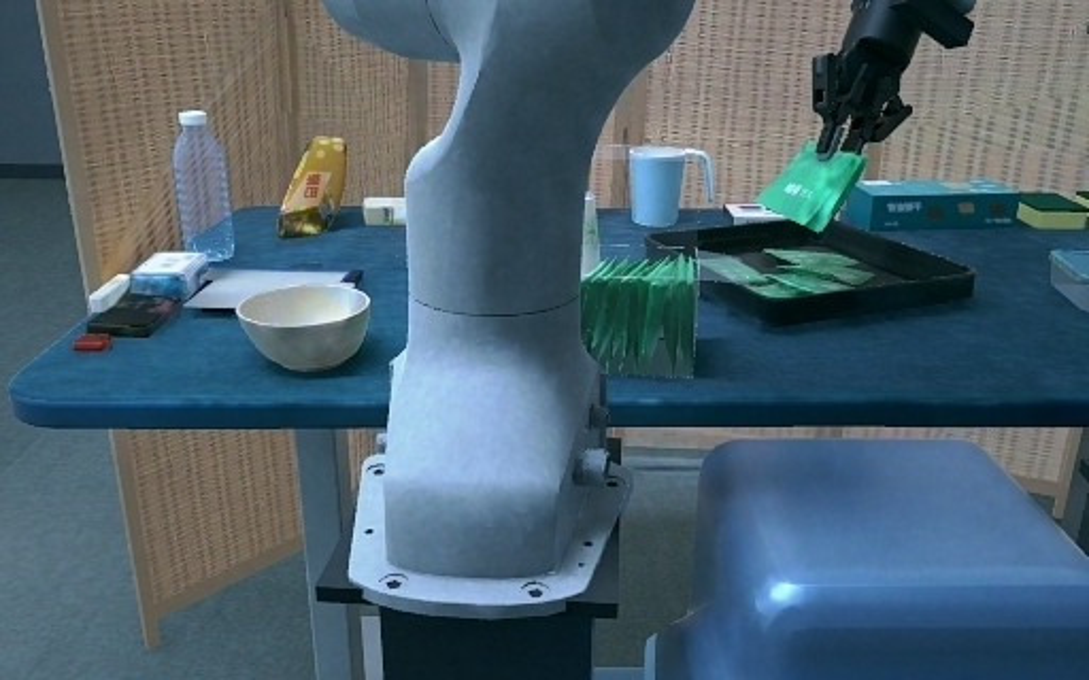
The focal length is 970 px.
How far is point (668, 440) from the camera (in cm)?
220.2
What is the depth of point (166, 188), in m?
1.44
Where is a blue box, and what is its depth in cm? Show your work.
Location: (928, 209)
Opposite edges: (846, 206), (1018, 206)
Size in pixels = 1018 - 846 = 172 px
Real size ≈ 23.0 cm
Depth = focal length × real size / size in pixels = 970 × 23.0 / 172 = 129.7 cm
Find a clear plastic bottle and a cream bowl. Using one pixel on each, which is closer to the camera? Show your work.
Clear plastic bottle: pixel (213, 241), depth ≈ 116.0 cm
Cream bowl: pixel (332, 324), depth ≈ 82.8 cm
Comparison: 82.8 < 116.0
Answer: cream bowl
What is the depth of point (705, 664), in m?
0.58
